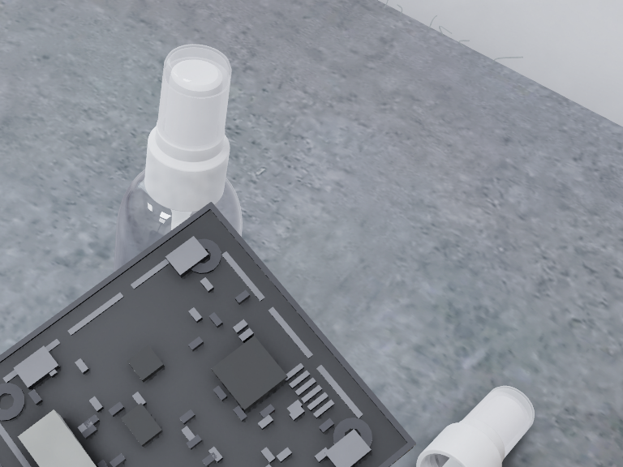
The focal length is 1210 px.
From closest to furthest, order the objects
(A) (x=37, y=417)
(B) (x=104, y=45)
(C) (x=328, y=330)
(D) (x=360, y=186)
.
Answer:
(A) (x=37, y=417)
(C) (x=328, y=330)
(D) (x=360, y=186)
(B) (x=104, y=45)

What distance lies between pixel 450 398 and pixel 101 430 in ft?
1.005

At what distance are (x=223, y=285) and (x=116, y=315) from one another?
0.043 feet

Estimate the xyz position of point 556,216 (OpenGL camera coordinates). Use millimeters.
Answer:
(104, 7, -511)

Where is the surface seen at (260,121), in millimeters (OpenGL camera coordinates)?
(-22, 49, -525)

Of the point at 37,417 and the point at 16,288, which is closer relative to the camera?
the point at 37,417

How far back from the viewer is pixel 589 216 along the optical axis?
514 mm

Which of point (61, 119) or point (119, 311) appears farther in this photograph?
point (61, 119)

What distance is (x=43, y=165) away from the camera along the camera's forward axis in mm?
484

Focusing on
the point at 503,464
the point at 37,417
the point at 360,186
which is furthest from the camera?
the point at 360,186

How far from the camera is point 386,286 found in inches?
18.34

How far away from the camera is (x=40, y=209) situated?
46.6cm

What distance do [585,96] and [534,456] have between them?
213 mm

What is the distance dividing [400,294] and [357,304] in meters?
0.019

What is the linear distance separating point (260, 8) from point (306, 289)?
0.184 metres

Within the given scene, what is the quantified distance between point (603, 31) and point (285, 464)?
1.471 feet

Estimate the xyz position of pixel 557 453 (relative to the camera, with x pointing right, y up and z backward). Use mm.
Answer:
(86, -77, -421)

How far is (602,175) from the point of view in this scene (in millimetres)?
536

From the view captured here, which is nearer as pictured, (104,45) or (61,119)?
(61,119)

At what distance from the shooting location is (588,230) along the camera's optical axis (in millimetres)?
508

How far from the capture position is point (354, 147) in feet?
1.714

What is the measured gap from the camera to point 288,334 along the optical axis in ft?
0.457

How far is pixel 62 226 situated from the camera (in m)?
0.461
